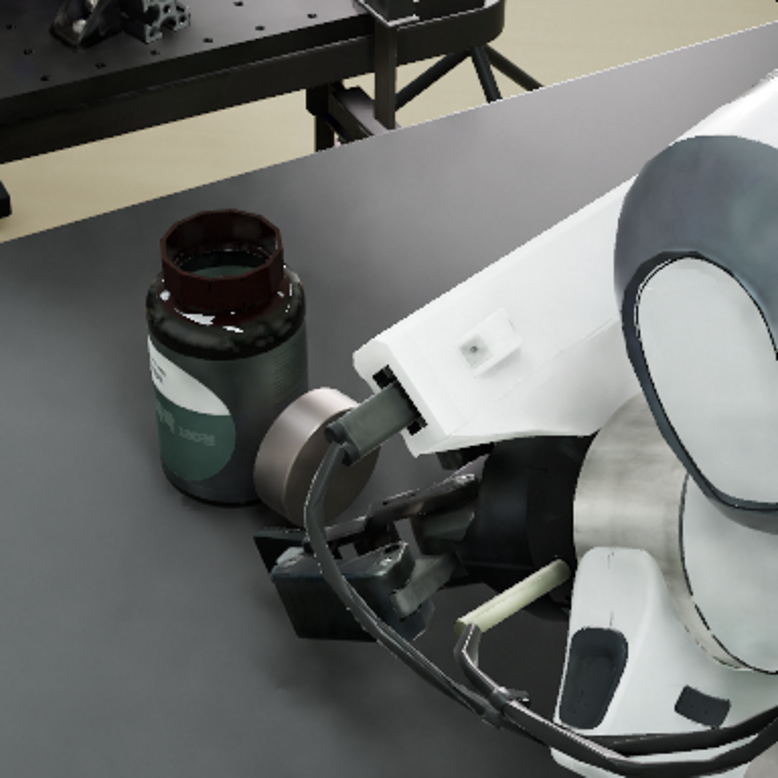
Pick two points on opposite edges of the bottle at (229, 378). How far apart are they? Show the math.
Actual span ≈ 12.2 cm
Edge pixels: (220, 210), (236, 508)
Span in pixels = √((236 - 220)² + (508 - 210)²) = 298 px
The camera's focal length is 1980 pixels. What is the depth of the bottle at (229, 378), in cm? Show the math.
Distance = focal length × actual span / span in pixels = 1980 × 12.2 / 298 = 81.1 cm
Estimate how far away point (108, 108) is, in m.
1.025
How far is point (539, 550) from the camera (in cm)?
63.1
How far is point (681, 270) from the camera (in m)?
0.499
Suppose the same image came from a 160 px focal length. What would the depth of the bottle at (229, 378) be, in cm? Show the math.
Distance = focal length × actual span / span in pixels = 160 × 12.2 / 298 = 6.6 cm
